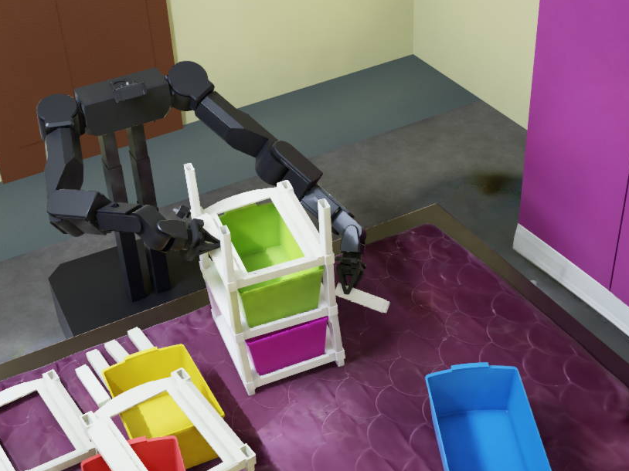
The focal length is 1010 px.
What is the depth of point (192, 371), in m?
2.70
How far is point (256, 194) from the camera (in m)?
2.83
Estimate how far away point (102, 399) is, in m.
2.77
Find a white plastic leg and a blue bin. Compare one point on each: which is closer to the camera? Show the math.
White plastic leg: pixel (374, 302), depth ~ 289.7 cm
Blue bin: pixel (467, 396), depth ~ 260.0 cm
Comparison: 260.0 < 289.7
Closer to the camera: blue bin
